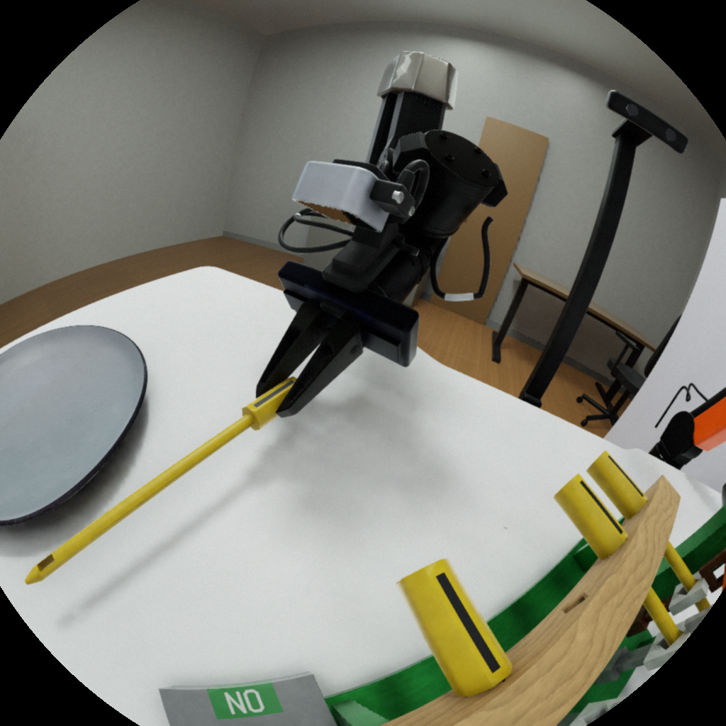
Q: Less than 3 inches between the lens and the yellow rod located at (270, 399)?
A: no
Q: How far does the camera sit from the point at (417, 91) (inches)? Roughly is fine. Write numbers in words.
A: eight inches
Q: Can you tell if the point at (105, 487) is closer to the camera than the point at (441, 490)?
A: yes
